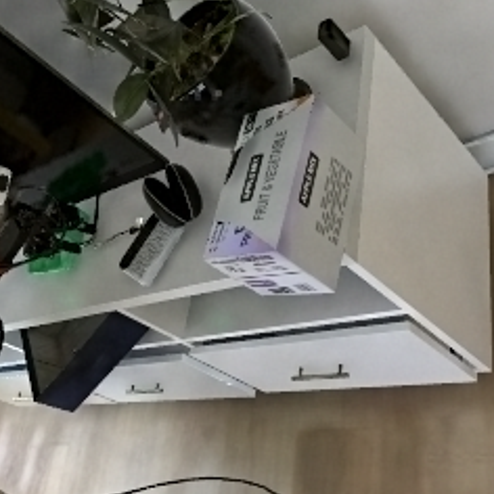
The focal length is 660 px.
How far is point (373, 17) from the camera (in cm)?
125.3
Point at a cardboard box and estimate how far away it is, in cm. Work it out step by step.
Position in the image: (258, 243)
Opposite edges: (264, 295), (307, 96)
Apparent size = √((307 − 264)² + (295 − 96)²) = 204 px
Actual size ≈ 29.9 cm
Depth = focal length × actual size ÷ apparent size = 660 × 29.9 ÷ 204 = 96.7 cm
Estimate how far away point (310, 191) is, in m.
0.92
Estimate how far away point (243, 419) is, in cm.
174.7
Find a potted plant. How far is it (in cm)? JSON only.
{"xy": [239, 57], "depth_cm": 99.2}
